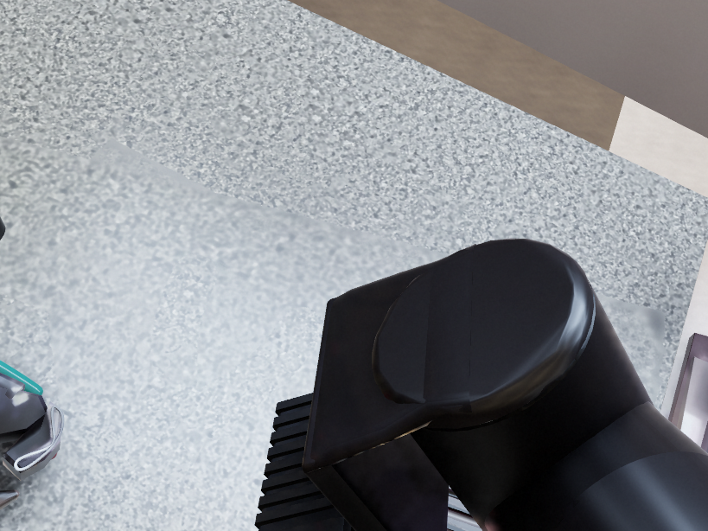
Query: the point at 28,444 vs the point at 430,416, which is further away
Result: the point at 28,444
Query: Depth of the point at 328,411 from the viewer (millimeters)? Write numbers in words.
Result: three hundred eighty-seven millimetres
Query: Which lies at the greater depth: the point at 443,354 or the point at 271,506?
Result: the point at 271,506
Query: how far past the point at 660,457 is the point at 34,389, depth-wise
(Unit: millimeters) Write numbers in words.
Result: five hundred fourteen millimetres
